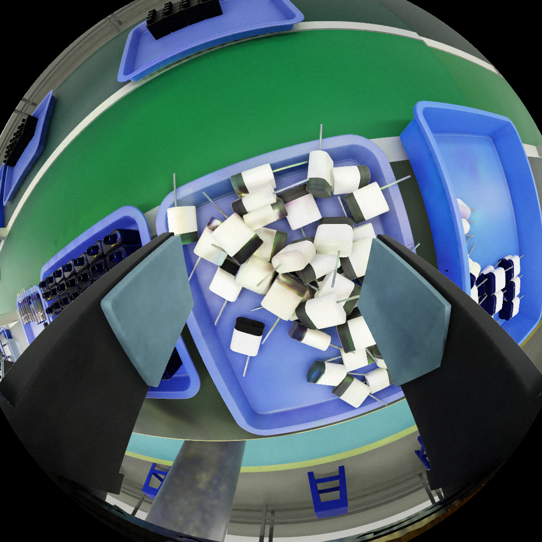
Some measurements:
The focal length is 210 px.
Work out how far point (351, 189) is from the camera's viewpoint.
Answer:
23.4 centimetres.
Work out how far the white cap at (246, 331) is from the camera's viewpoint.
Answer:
26.4 centimetres.
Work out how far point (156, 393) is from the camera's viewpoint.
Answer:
27.7 centimetres.
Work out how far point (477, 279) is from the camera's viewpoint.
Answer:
24.4 centimetres.
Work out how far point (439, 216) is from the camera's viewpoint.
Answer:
21.6 centimetres.
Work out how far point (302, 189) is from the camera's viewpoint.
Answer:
23.2 centimetres.
